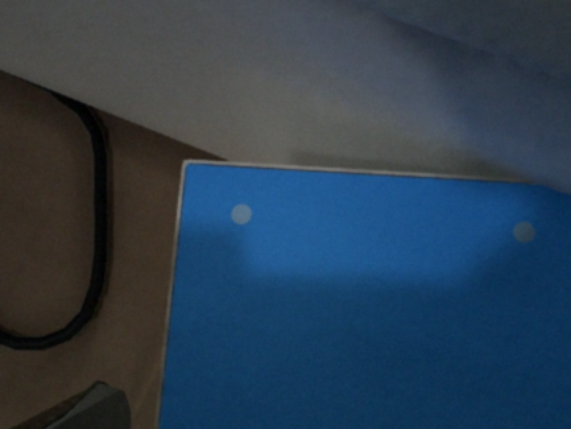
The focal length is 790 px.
Q1. Less than 20 cm between the lens and pixel (462, 285)? Write 1 for yes and 0 for no.
A1. 1

Q2. Please report the distance between the lens and pixel (439, 99). Use cm. Reply in plain English.
A2. From the viewpoint of this photo, pixel (439, 99) is 11 cm away.

Q3. Taking pixel (405, 29) as the closer one, how much farther is pixel (311, 372)? Use cm. Reply in plain English.
A3. Along the depth axis, pixel (311, 372) lies beyond pixel (405, 29) by 3 cm.

Q4. Is pixel (38, 262) nearer to the camera than pixel (77, 44), or the other way round? Reply in plain English.
A4. Between pixel (77, 44) and pixel (38, 262), the one that comes first in depth is pixel (77, 44).

Q5. What is the depth value of pixel (261, 346)? Use cm. Reply in plain English.
A5. From the viewpoint of this photo, pixel (261, 346) is 13 cm away.

